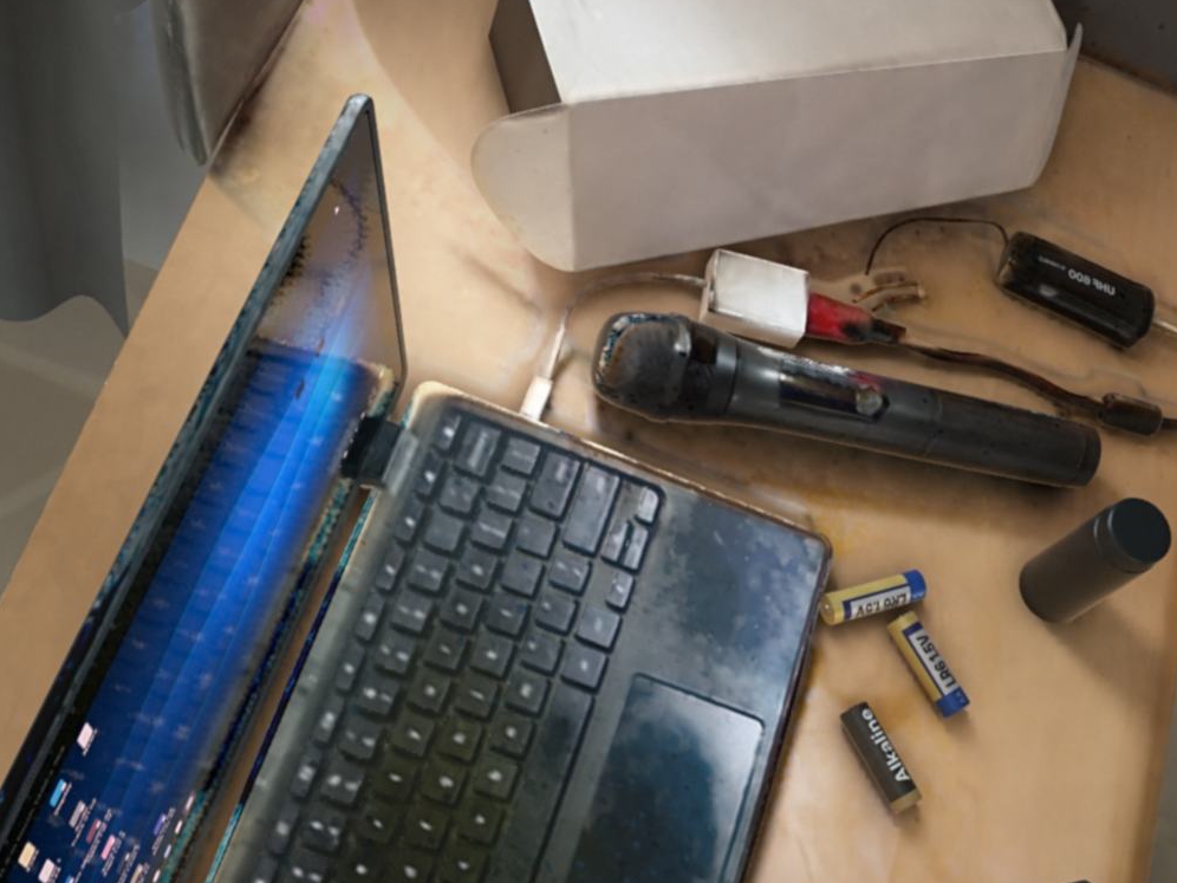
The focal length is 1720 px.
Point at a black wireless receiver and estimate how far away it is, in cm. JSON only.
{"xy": [1058, 283], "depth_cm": 87.9}
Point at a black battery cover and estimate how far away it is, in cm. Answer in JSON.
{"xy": [1084, 576], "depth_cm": 78.2}
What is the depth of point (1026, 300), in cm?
89.4
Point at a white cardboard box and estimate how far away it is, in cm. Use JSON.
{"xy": [748, 117], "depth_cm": 79.6}
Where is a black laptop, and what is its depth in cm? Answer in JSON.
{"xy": [387, 845], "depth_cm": 69.3}
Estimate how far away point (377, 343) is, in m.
0.70
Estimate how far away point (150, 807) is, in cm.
59.7
